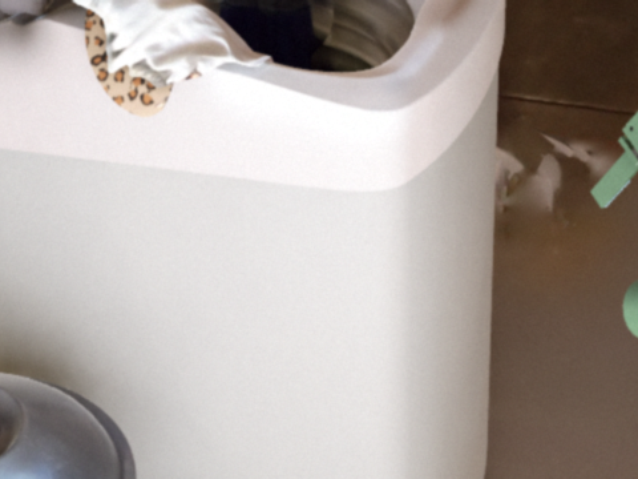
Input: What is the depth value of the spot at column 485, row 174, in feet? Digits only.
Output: 9.8
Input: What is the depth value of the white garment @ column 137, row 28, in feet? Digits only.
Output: 8.3
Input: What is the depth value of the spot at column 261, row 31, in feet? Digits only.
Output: 10.2
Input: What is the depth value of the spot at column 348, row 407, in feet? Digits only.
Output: 9.3
